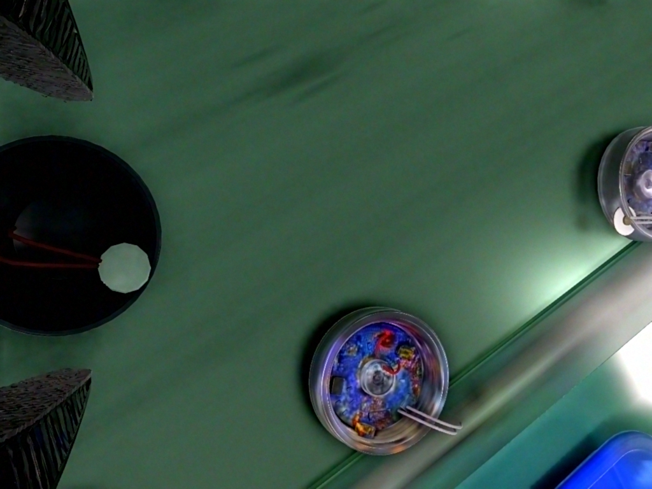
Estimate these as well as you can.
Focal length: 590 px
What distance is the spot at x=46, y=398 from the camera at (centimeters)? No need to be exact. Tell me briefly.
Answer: The camera sees the spot at x=46, y=398 at a depth of 15 cm.
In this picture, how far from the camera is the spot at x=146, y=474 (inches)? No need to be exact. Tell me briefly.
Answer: The depth of the spot at x=146, y=474 is 10 in.
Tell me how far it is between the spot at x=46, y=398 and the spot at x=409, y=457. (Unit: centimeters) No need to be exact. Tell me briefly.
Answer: Straight-line distance, the spot at x=46, y=398 to the spot at x=409, y=457: 20 cm.
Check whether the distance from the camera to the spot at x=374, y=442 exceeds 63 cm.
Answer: no
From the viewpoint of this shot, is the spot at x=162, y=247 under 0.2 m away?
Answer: no
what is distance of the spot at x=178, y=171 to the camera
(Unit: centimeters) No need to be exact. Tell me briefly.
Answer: The z-distance from the camera to the spot at x=178, y=171 is 27 cm.
